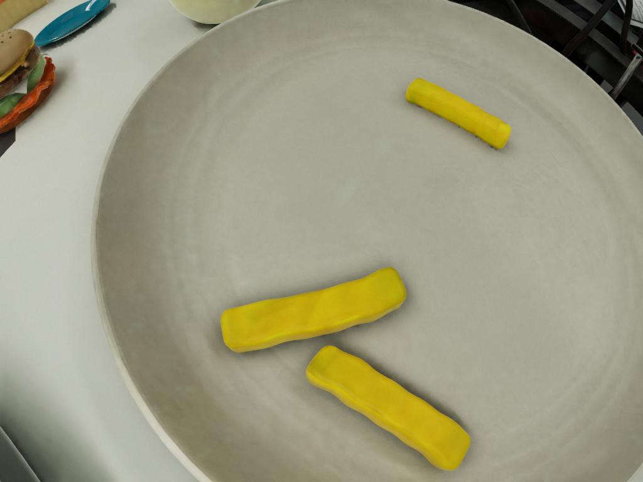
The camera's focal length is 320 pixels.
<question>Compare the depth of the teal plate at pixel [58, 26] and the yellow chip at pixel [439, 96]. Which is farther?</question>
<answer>Of the teal plate at pixel [58, 26] and the yellow chip at pixel [439, 96], the one with the larger depth is the teal plate.</answer>
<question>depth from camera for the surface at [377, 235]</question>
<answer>The depth of the surface at [377, 235] is 11.2 centimeters.</answer>
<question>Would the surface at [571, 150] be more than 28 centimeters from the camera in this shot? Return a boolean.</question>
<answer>False</answer>
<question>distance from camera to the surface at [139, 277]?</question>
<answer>From where the picture was taken, the surface at [139, 277] is about 8.5 centimeters away.</answer>
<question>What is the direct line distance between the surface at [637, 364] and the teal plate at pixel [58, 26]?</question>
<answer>The distance from the surface at [637, 364] to the teal plate at pixel [58, 26] is 54.3 centimeters.</answer>
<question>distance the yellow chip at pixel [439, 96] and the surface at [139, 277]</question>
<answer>The segment joining the yellow chip at pixel [439, 96] and the surface at [139, 277] has a length of 14.1 centimeters.</answer>
